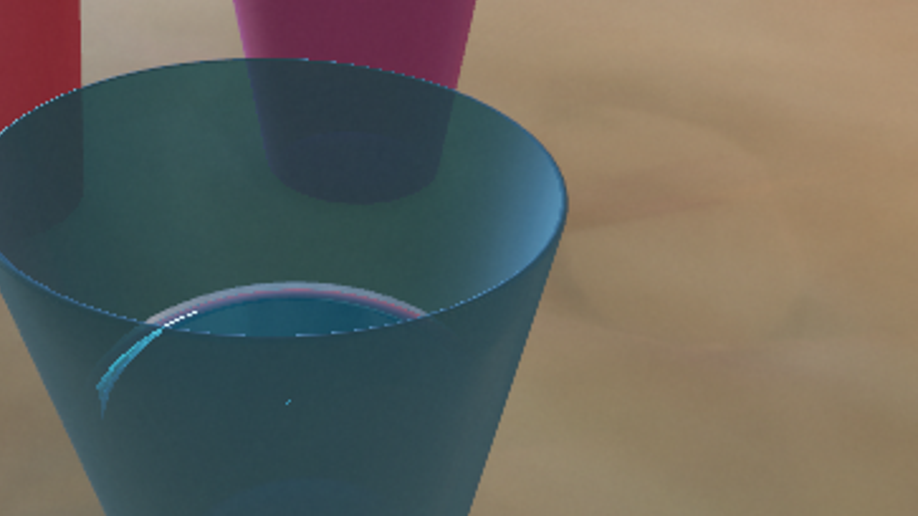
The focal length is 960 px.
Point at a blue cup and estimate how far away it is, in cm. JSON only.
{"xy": [317, 400], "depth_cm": 10.6}
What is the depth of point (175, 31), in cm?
37.8
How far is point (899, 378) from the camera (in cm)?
24.6
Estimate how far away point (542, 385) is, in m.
0.229
